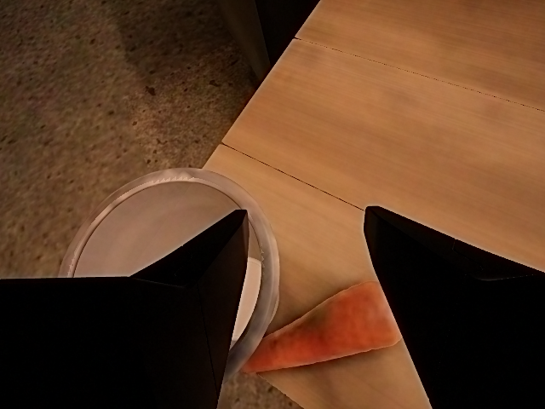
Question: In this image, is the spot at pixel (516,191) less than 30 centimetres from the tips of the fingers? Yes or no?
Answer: Yes.

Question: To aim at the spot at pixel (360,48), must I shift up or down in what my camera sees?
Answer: Up.

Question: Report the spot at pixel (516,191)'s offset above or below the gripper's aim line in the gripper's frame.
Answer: Down: 3.9 centimetres.

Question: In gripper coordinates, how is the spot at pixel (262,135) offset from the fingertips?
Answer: Left: 2.5 centimetres / down: 1.4 centimetres / forward: 20.0 centimetres.

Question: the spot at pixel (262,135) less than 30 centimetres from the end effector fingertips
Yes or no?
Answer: Yes.

